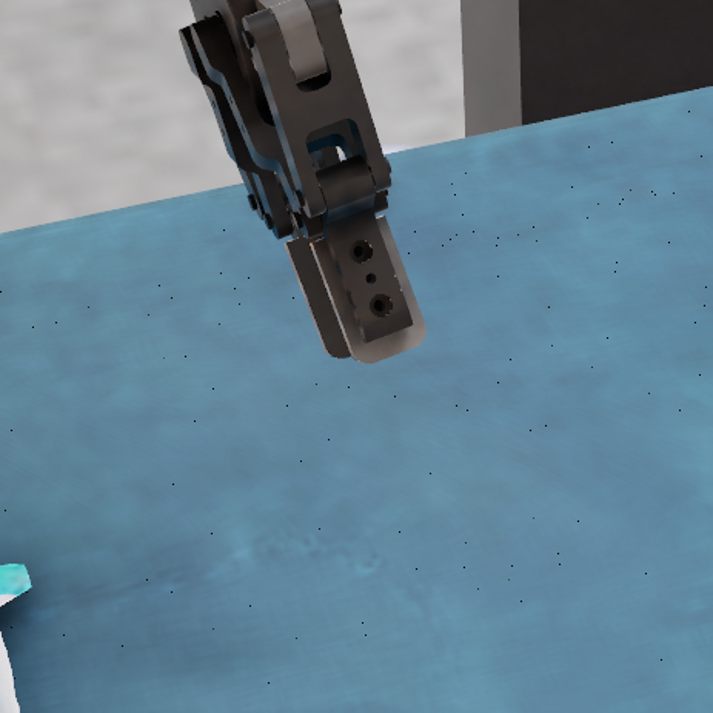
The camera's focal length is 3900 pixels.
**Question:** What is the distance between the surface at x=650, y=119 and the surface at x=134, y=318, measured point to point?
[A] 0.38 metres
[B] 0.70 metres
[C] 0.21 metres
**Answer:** C

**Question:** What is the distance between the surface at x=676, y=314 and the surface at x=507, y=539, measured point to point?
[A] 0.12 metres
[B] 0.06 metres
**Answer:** A

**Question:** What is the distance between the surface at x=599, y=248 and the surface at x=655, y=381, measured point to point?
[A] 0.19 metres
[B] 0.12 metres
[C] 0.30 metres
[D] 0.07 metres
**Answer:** D

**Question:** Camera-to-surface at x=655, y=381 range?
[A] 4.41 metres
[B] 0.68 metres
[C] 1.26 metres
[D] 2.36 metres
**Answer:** C

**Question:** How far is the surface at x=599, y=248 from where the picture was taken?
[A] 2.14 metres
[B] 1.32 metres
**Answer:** B

